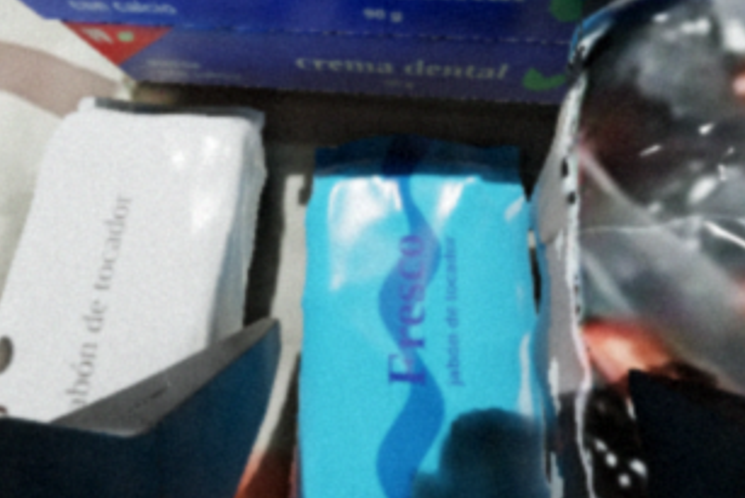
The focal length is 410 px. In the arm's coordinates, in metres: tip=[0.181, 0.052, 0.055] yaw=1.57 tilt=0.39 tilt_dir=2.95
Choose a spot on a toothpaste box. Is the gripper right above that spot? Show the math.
Toothpaste box: at (188, 59)
Spot straight below the gripper: (405, 334)
Gap right in the picture ≈ -0.067 m
Gap up in the picture ≈ 0.080 m
Picture right, in the arm's axes = (cos(yaw), sin(yaw)) = (cos(1.57), sin(1.57)) = (0.001, 1.000)
Picture up, in the arm's axes = (-sin(yaw), cos(yaw)) = (-1.000, 0.001)
Move = gap right · picture right + gap up · picture up = -0.067 · (0.001, 1.000) + 0.080 · (-1.000, 0.001) = (-0.080, -0.067) m
New position = tip + move = (0.181, 0.052) + (-0.080, -0.067) = (0.101, -0.015) m
Length of the move = √((-0.080)² + (-0.067)²) = 0.104 m
Lined up (within 0.02 m)? 0.104 ≥ 0.02, so no
